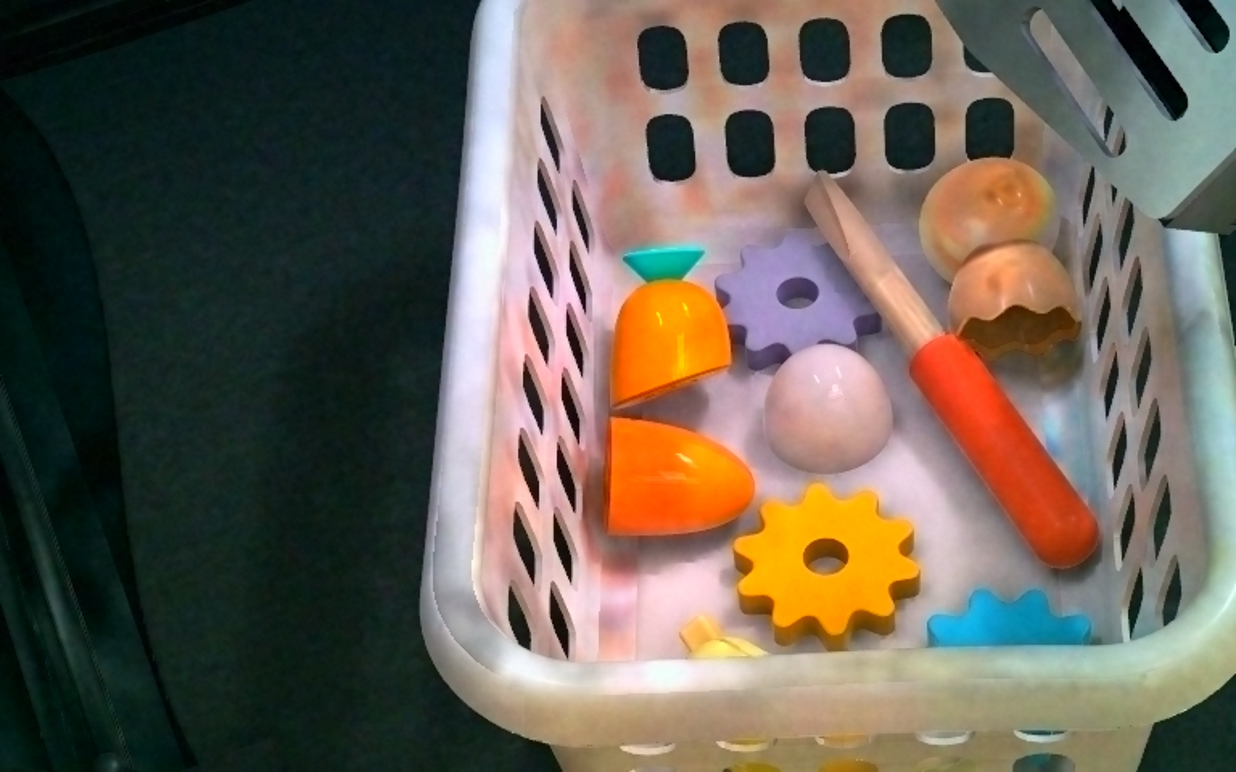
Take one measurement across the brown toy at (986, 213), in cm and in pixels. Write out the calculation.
Real size ≈ 4.4 cm
Opposite edges: (920, 235), (1053, 192)
Size in pixels = √((1053 − 920)² + (235 − 192)²) = 140 px
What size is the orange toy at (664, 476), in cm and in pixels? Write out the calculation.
Real size ≈ 4.3 cm
Opposite edges: (603, 476), (751, 476)
Size in pixels = 751 − 603 = 148 px
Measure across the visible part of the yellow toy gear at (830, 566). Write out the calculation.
Real size ≈ 4.6 cm
Opposite edges: (745, 576), (908, 558)
Size in pixels = √((908 − 745)² + (576 − 558)²) = 164 px
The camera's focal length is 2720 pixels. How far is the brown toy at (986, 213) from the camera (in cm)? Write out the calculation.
Depth = focal length × real size / size in pixels = 2720 × 4.4 / 140 = 85.5 cm
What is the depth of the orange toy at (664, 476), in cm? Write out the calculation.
Depth = focal length × real size / size in pixels = 2720 × 4.3 / 148 = 79.0 cm
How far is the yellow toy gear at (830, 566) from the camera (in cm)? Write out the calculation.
Depth = focal length × real size / size in pixels = 2720 × 4.6 / 164 = 76.3 cm
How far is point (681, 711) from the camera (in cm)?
62.4
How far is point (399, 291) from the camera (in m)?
0.868
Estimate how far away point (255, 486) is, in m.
0.822
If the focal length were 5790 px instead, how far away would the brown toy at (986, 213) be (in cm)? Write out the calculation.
Depth = focal length × real size / size in pixels = 5790 × 4.4 / 140 = 182.0 cm
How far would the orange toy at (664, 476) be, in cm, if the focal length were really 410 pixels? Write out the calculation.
Depth = focal length × real size / size in pixels = 410 × 4.3 / 148 = 11.9 cm
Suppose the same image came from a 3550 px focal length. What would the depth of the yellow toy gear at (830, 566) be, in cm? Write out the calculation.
Depth = focal length × real size / size in pixels = 3550 × 4.6 / 164 = 99.6 cm
